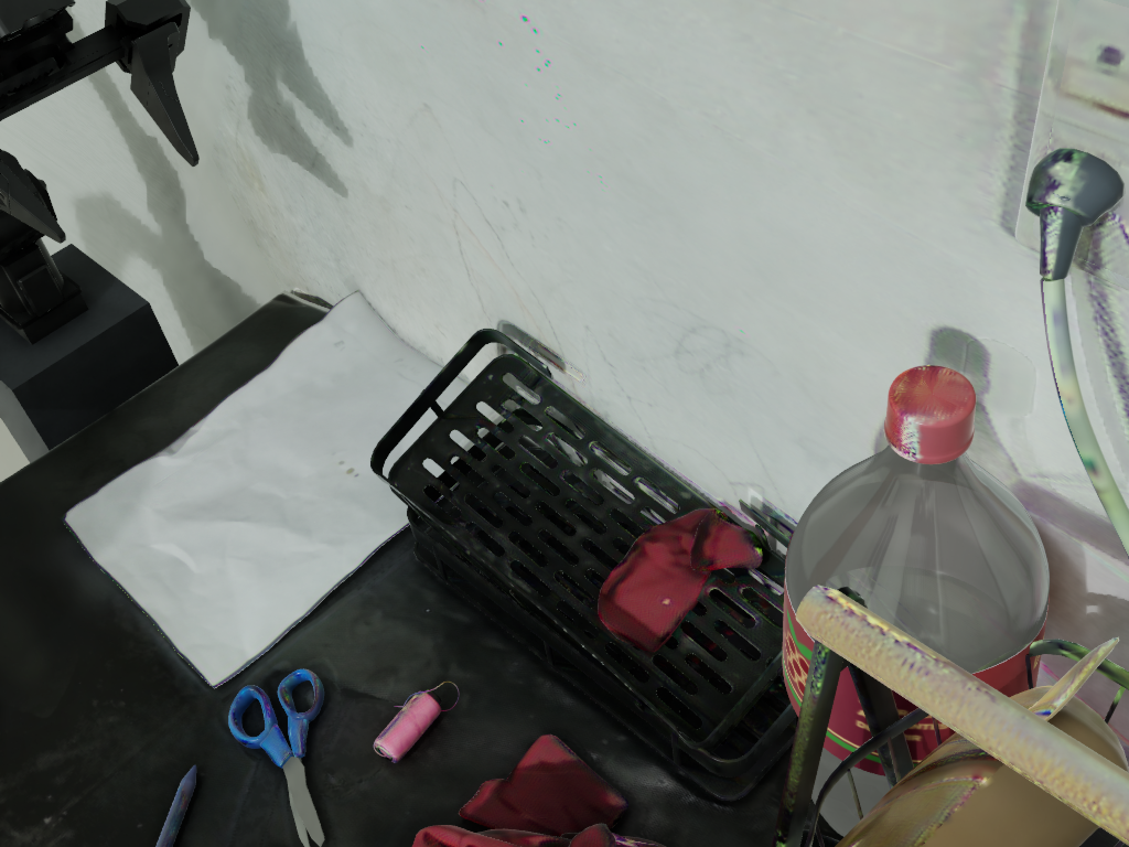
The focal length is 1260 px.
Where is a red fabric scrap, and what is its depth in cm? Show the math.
Location: (676, 568)
Endpoints: (606, 627), (733, 523)
Apparent span = √((733 − 606)² + (627 − 523)²) = 164 px
Real span ≈ 10.3 cm
Depth = focal length × real span ÷ apparent span = 1260 × 10.3 ÷ 164 = 79.1 cm
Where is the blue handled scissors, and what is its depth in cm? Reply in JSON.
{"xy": [298, 795], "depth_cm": 77.8}
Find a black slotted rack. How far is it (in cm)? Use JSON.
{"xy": [745, 688], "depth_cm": 76.2}
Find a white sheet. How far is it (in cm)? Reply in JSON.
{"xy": [301, 450], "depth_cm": 97.1}
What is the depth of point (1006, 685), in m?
0.552
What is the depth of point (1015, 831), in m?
0.446
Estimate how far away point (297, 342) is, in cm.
101.8
